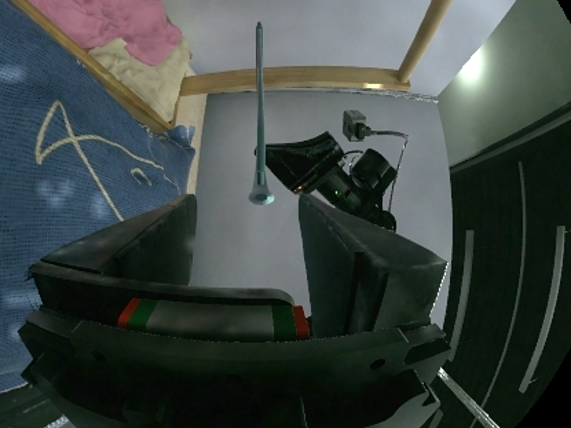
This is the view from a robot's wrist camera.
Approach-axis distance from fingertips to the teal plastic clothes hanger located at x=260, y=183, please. about 5.5cm
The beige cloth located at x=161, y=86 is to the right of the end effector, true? nope
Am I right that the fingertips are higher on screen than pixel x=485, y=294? yep
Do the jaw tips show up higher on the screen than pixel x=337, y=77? nope
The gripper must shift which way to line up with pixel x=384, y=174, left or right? right
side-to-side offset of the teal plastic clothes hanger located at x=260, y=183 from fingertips 0.8cm to the right
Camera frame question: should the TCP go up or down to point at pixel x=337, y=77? up
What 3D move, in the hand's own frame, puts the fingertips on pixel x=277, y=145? 3.9cm to the right, then 3.3cm up, then 26.3cm forward
